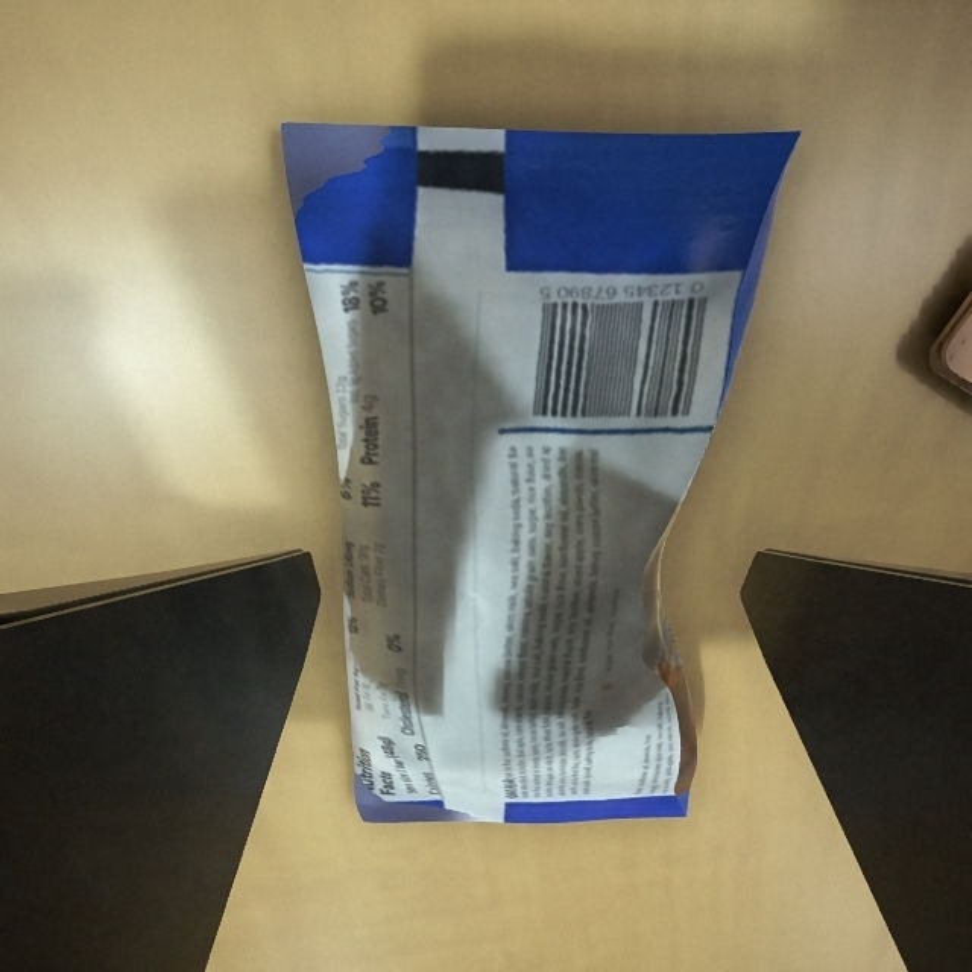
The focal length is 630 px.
the blue white packet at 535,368 forward separation from fingertips along the tool axis (centimeters) ... 1.2
side offset from the fingertips to the spot at 142,284 (centimeters; count left as positive) ... 6.3
left or right from the fingertips to the spot at 931,365 ... right
the spot at 142,284 approach-axis distance ahead of gripper (centimeters) ... 2.5
the spot at 140,63 left or right of hand ... left
the spot at 140,63 depth estimate (centimeters) ... 9.1
forward fingertip travel left to the spot at 931,365 (centimeters) ... 2.8
